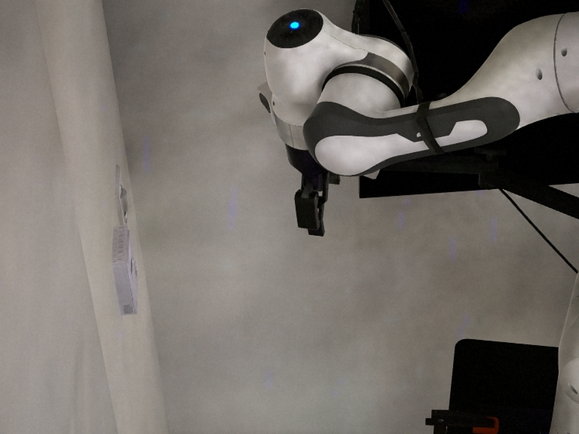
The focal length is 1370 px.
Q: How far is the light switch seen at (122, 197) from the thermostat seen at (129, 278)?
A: I get 0.6ft.
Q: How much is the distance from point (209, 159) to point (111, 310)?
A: It's about 1.6ft.
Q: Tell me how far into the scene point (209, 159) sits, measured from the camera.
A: Roughly 7.9ft from the viewpoint.
